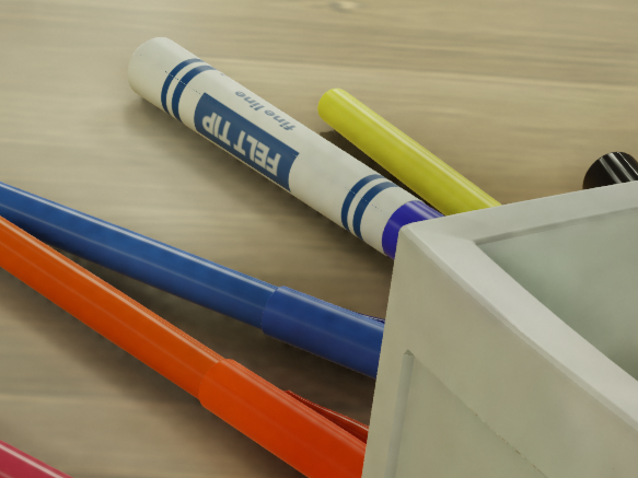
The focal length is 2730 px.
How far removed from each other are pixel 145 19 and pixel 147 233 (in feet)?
0.375

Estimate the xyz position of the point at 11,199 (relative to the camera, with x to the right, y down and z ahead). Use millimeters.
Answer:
(-64, -8, 572)

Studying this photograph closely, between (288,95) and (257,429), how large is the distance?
0.536ft

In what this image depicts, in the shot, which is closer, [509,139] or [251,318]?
[251,318]

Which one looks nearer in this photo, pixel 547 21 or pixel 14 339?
pixel 14 339

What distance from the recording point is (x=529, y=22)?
713mm

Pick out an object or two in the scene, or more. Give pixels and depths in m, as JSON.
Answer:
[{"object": "white marker", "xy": [280, 135], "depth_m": 0.604}, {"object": "yellow marker", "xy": [383, 147], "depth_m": 0.618}, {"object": "orange marker", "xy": [185, 350], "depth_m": 0.524}, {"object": "blue marker", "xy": [230, 298], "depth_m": 0.549}]

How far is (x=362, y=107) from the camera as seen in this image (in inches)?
24.82

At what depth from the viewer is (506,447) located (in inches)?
14.97

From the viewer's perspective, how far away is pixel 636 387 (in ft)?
1.189

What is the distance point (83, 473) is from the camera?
19.72 inches

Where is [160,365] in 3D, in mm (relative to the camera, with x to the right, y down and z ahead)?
(-31, 24, 526)

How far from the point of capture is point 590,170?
1.999 feet

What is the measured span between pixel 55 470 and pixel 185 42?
216mm

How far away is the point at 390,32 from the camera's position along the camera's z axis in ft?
2.287

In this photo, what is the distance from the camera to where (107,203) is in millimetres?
596

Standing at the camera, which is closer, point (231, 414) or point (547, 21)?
point (231, 414)

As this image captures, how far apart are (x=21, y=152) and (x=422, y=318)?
23.7 centimetres
